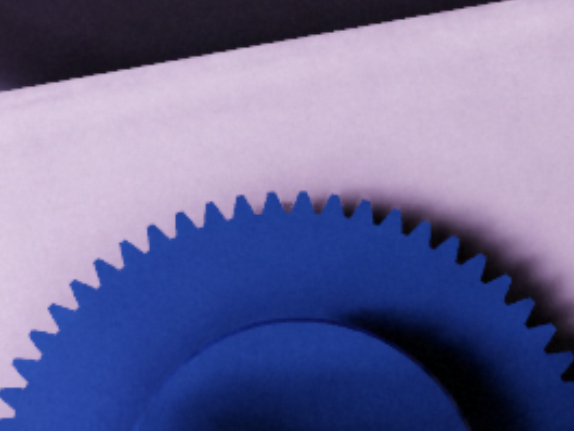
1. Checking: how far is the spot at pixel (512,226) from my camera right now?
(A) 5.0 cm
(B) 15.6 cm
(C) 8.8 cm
B
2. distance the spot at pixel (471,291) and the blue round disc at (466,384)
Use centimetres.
0.9 cm
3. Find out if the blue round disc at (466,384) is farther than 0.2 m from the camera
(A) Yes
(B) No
B
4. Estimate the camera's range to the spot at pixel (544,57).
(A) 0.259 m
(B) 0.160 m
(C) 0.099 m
B
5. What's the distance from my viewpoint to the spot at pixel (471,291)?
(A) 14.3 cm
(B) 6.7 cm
A
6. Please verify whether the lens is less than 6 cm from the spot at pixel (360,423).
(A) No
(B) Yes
A
